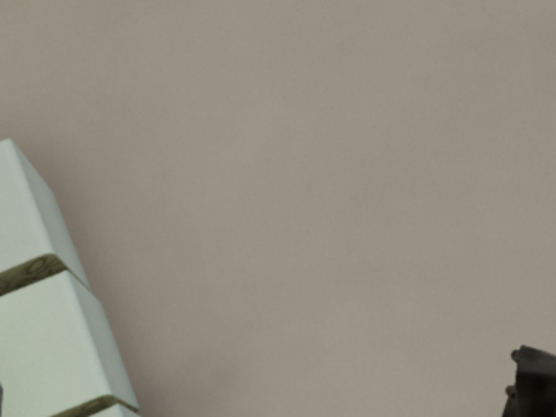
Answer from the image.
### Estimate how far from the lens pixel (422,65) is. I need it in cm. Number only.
22.2

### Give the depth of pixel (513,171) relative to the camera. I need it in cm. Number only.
21.6

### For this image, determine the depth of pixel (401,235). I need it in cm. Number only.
21.3

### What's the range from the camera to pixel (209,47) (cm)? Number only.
22.3

